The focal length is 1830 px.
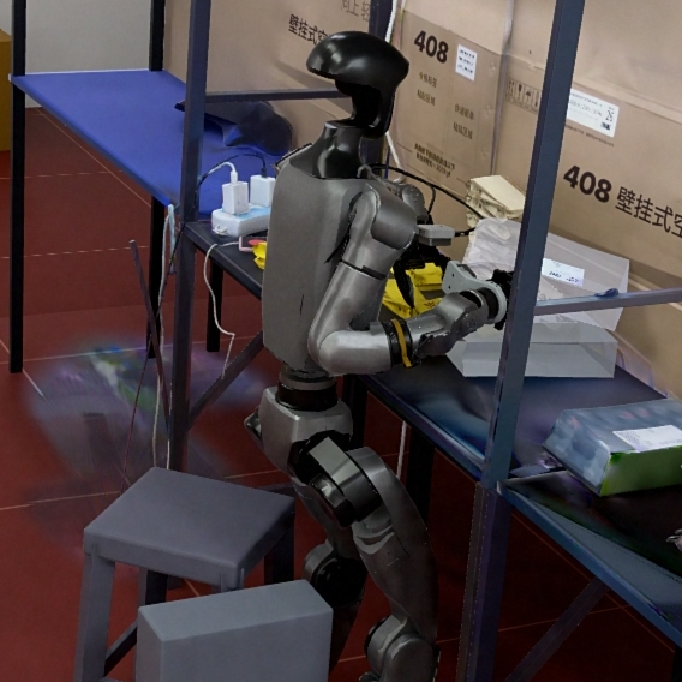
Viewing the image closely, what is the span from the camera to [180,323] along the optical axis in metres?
3.459

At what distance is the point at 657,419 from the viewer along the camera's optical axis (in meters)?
2.526

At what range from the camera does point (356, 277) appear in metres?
2.485

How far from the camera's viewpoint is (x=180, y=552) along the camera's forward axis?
9.507 ft

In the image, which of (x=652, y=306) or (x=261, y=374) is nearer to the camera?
(x=652, y=306)

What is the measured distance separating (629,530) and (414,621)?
536 mm

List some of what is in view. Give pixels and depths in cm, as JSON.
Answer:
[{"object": "white power strip", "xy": [231, 227], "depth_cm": 333.2}, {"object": "stool", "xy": [241, 519], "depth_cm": 301.3}, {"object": "white charger", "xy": [239, 203], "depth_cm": 334.4}]

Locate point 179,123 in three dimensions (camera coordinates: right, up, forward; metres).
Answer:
(-0.361, 0.487, 4.072)

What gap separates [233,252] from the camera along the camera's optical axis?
3.256 m

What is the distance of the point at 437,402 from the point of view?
8.798 ft

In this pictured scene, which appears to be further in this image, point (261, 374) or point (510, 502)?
point (261, 374)

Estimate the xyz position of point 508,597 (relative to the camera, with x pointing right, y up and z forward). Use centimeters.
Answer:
(34.3, -52.4, 373.8)

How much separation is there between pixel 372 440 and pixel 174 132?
0.928 m

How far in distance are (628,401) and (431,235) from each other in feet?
1.387

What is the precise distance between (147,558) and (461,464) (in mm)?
646

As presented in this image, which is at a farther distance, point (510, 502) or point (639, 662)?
point (639, 662)

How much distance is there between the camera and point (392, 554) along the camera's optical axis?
106.17 inches

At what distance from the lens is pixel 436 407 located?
2.664 metres
